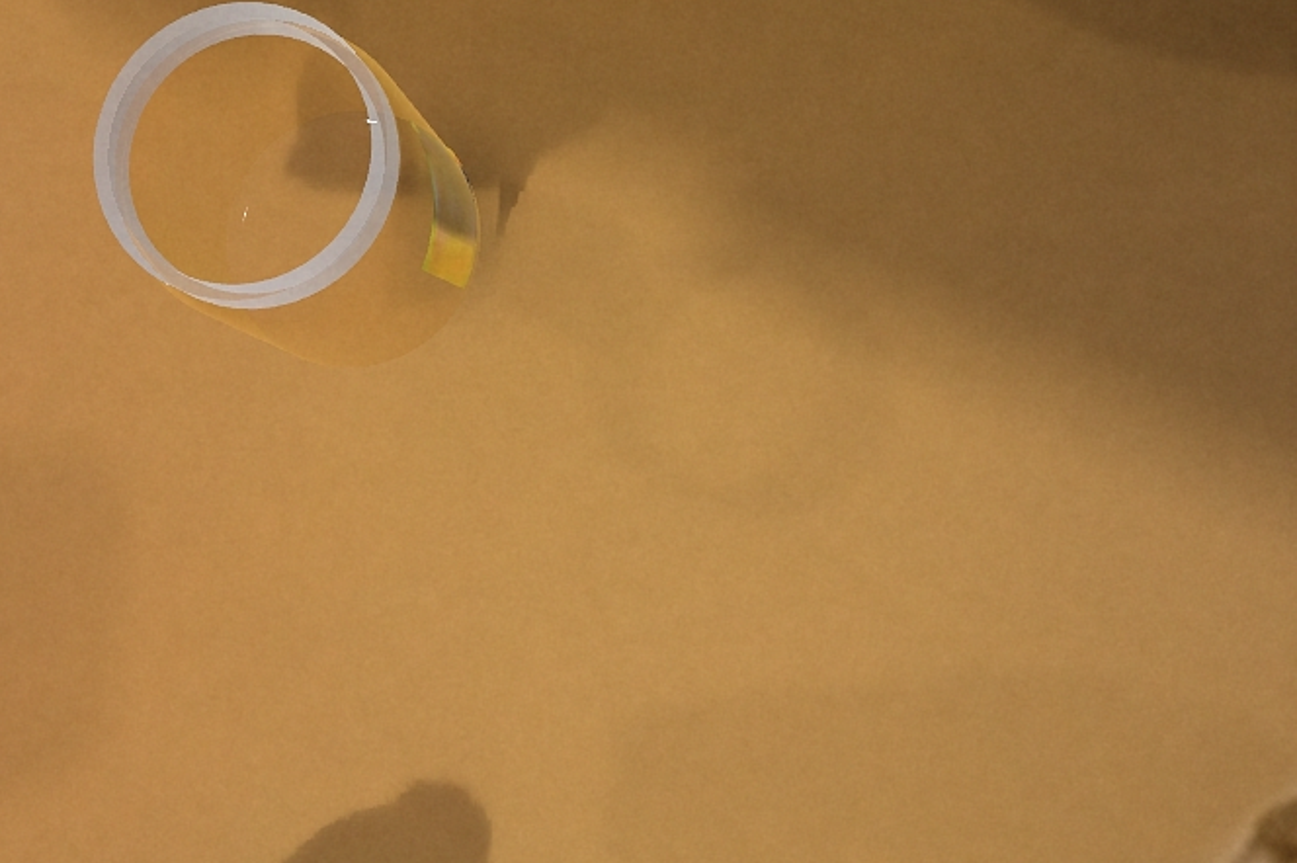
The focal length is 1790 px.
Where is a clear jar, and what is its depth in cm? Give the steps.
Position in the image: (377, 209)
Edges: (206, 314), (375, 60)
Span in the image = sqrt((375 - 206)**2 + (314 - 60)**2) = 305 px
Physical span ~ 4.1 cm
Depth = focal length * physical span / span in the image = 1790 * 4.1 / 305 = 24.1 cm
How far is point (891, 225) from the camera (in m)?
0.278
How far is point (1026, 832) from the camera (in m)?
0.267
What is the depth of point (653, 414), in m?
0.281
